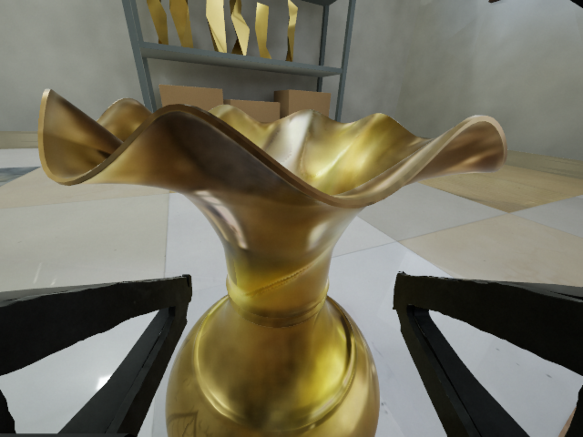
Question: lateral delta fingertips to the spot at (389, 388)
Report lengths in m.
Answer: 0.132 m to the right

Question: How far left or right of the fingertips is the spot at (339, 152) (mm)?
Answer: 23 mm to the right

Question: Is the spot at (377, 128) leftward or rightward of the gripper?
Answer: right

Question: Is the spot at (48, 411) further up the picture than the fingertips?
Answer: no

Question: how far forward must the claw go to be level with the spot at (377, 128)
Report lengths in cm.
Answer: approx. 2.2 cm

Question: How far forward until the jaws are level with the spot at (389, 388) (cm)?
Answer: approx. 16.6 cm

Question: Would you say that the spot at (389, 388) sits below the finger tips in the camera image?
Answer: yes

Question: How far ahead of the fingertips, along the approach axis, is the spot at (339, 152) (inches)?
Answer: approx. 1.1 in

